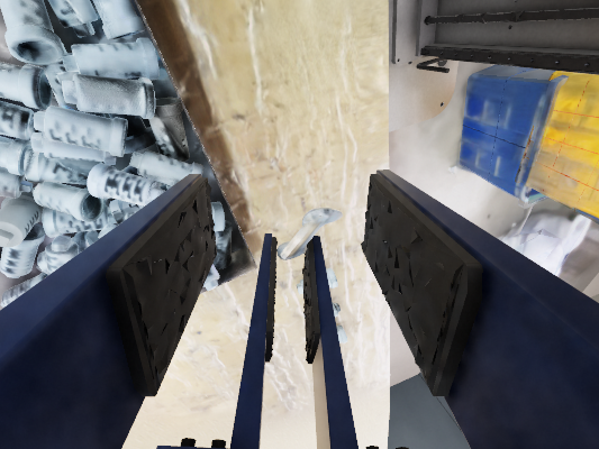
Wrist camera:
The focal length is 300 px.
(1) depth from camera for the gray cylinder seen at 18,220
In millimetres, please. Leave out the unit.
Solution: 132
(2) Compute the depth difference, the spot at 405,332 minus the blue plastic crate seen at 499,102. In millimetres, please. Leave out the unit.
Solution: -1170
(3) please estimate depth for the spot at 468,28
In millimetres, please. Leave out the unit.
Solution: 642
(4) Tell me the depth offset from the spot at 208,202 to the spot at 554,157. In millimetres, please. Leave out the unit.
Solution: 1023
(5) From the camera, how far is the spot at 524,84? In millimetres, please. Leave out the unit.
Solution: 1115
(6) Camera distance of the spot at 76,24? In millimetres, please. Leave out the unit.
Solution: 114
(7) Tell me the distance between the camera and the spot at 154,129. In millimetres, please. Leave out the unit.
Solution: 145
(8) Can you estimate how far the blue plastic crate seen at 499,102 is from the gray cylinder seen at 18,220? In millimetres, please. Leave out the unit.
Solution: 1498
